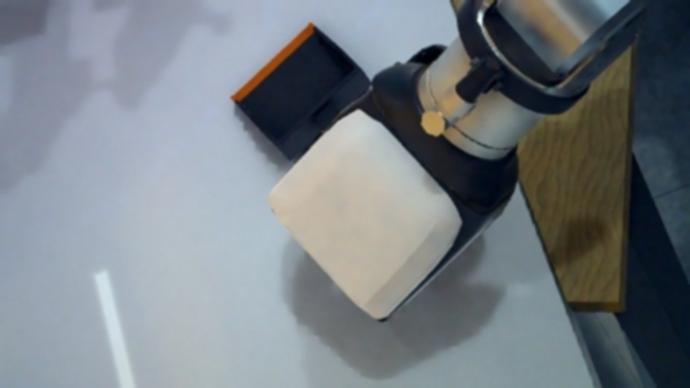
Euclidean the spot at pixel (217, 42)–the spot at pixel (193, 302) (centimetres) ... 16
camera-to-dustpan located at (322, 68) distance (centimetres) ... 91
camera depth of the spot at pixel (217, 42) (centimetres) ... 95
